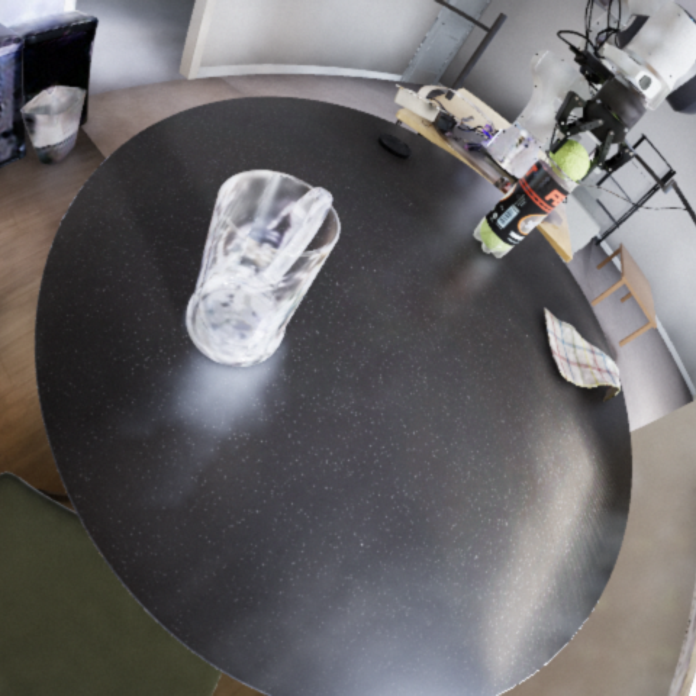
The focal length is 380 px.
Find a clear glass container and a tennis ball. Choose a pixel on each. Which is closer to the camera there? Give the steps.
Clear glass container: at (266, 218), depth ≈ 29.3 cm
Tennis ball: at (567, 154), depth ≈ 40.4 cm
Depths: 29.3 < 40.4
Answer: clear glass container
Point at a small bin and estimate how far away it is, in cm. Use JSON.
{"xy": [52, 123], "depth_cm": 111.8}
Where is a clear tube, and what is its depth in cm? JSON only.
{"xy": [531, 206], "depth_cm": 48.8}
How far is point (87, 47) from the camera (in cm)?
113.1
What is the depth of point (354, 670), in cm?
23.5
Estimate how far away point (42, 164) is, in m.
1.308
